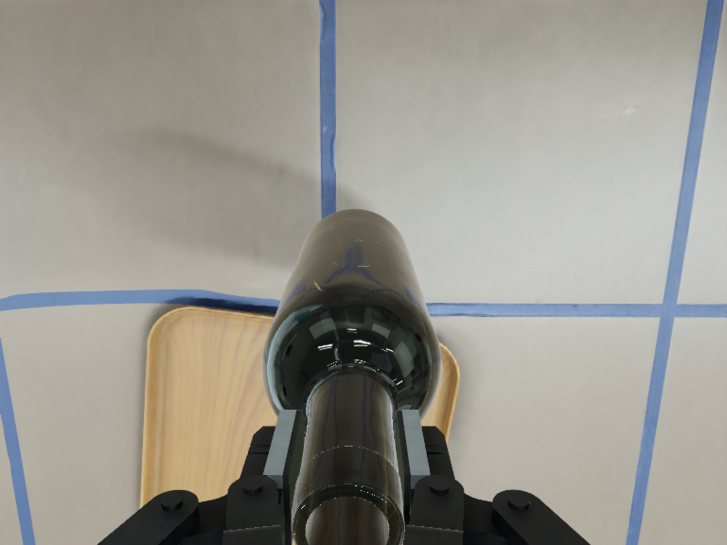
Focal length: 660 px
Work out how far the spot at (x=460, y=290) is from the camera's viewpoint.
Somewhere near 45.9 centimetres.
what's the real distance the spot at (x=640, y=387) to the spot at (x=270, y=466)
It comes to 38.6 centimetres.
Am I right that the spot at (x=640, y=387) is closer to the camera than the spot at (x=270, y=466), or not? Return a boolean.
False
How far does the spot at (x=622, y=263) lie from the point of view of this shot?
The depth is 45.3 centimetres.
please estimate depth for the spot at (x=412, y=161)
Around 43.3 centimetres.
The spot at (x=685, y=113) — depth?
It's about 42.4 centimetres away.
